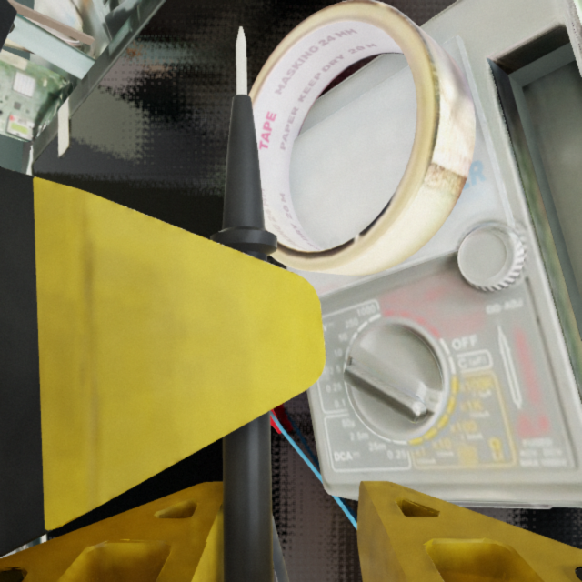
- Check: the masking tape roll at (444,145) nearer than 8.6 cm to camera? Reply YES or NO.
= NO
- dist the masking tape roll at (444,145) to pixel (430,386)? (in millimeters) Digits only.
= 76
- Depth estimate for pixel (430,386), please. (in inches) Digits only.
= 6.6
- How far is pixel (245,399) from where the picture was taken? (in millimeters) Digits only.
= 63
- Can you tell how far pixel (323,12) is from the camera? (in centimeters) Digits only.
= 17.3
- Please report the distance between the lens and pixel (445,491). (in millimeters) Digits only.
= 165
